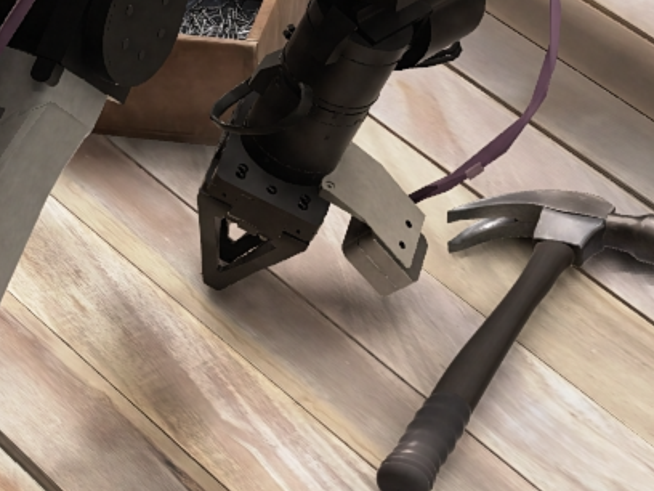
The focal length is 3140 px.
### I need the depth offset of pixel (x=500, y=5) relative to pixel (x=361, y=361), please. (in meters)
~0.30 metres.

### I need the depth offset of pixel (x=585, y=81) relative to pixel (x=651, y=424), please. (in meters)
~0.28 metres.

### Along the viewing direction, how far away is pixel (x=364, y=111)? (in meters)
~1.70 metres.

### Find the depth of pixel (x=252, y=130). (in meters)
~1.68 metres.

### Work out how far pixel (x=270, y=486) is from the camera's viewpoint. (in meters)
~1.65 metres.

